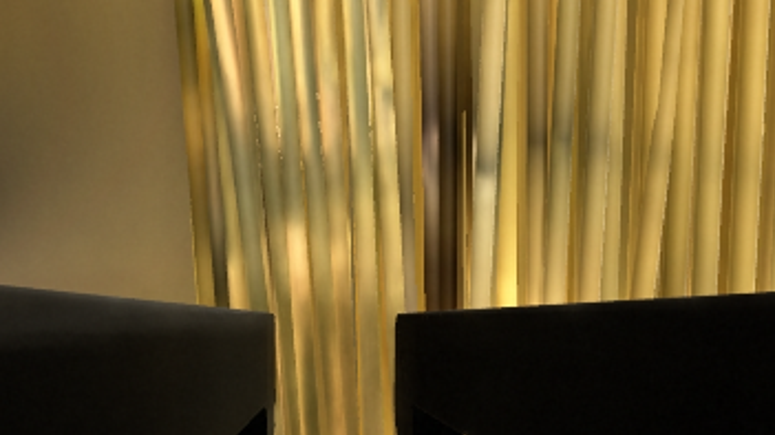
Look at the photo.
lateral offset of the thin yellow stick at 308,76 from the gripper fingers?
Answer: left: 0.4 cm
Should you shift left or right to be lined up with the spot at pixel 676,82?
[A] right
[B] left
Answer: A
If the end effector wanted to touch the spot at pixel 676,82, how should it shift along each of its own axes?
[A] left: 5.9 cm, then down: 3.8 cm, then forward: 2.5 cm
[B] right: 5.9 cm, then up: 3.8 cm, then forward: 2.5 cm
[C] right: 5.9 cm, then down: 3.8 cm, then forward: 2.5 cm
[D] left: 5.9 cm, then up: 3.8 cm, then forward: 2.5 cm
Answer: B
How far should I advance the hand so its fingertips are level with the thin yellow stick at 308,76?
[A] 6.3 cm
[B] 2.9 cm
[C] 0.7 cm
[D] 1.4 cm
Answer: B
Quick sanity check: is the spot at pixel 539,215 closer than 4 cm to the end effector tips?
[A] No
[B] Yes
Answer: A
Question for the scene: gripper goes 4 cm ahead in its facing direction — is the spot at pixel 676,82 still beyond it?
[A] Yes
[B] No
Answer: B
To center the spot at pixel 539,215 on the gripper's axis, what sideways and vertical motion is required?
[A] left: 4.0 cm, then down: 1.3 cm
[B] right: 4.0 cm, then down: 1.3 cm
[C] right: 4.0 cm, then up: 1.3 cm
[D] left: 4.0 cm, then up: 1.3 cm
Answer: C
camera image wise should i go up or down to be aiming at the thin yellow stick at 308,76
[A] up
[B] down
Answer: A
